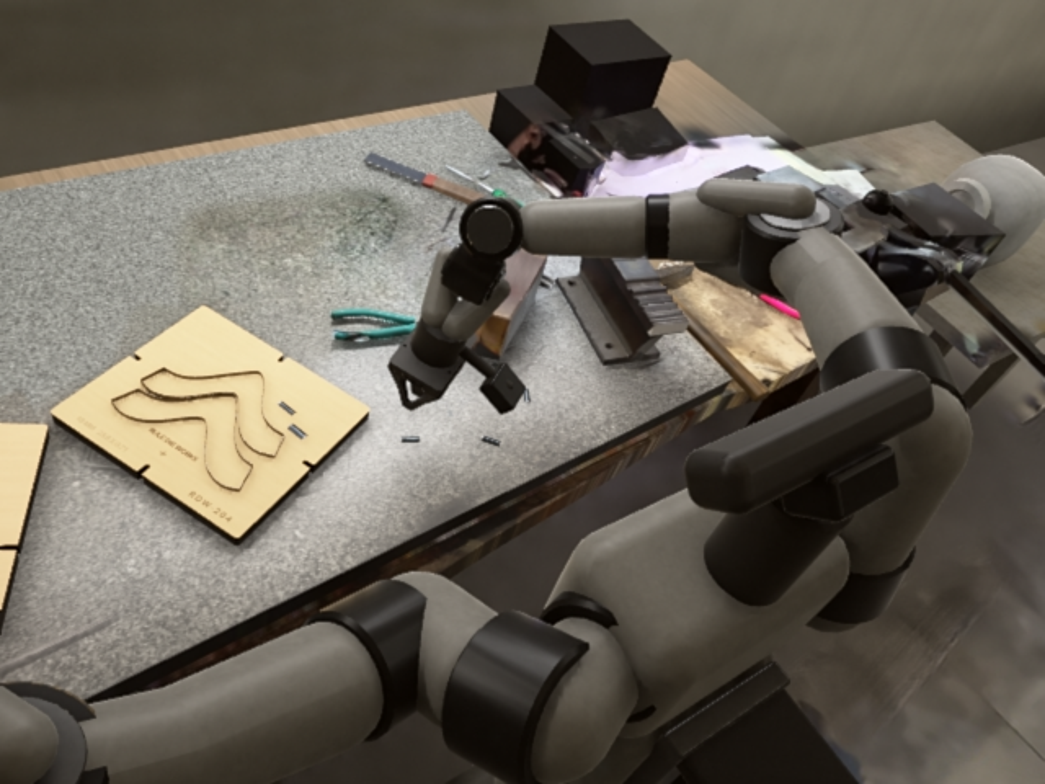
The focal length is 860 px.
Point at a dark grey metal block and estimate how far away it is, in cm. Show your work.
Location: (606, 288)
Endpoints: (583, 329), (659, 284)
Size in the image = sqrt((659 - 583)^2 + (329 - 284)^2) = 88 px
Real size: about 13.1 cm
Distance from the camera = focal length * real size / size in the image = 860 * 13.1 / 88 = 128.0 cm
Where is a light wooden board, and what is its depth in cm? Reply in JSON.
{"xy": [177, 407], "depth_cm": 99.0}
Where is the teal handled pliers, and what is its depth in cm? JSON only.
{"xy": [400, 332], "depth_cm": 115.9}
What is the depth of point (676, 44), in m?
2.457
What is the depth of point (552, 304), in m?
1.291
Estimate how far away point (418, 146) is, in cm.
148.6
